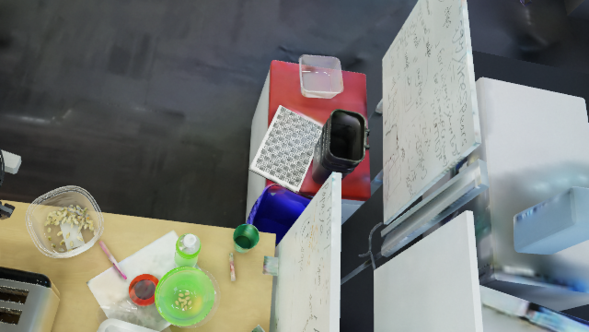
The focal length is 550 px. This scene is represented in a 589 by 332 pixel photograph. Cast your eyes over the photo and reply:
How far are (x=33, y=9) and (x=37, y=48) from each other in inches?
8.84

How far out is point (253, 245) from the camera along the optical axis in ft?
5.317

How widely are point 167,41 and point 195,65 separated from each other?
0.189 meters

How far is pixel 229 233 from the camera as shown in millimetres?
1667

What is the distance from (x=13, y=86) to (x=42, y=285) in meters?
1.488

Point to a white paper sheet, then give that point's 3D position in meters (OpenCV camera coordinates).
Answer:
(158, 250), at (-0.393, 0.244, 1.597)

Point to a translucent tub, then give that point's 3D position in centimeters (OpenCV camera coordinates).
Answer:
(317, 77), at (9.0, -35.0, 220.1)

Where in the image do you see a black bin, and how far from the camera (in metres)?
(345, 136), 2.006 metres

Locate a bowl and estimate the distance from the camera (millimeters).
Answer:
(209, 293), 1502 millimeters

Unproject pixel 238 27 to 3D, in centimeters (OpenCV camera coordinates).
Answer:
(-29.3, -72.9, 290.6)

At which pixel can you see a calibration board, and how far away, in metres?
(294, 151), 2.035 metres

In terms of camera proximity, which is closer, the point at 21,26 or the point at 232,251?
the point at 232,251

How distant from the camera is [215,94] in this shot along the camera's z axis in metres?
2.710

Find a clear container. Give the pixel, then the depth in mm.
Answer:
(81, 196), 1534 mm

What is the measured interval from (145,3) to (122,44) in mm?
284

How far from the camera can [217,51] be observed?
2.815 m

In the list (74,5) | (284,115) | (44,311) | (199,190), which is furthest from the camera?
(74,5)

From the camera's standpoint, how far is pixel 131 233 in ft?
5.247

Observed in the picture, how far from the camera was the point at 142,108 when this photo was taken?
258.9cm

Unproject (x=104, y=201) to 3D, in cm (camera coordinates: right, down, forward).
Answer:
(-81.6, 15.2, 237.1)

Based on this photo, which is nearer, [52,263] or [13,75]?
[52,263]

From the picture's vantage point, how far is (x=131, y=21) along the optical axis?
2767 millimetres

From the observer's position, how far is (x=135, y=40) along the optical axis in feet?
8.957
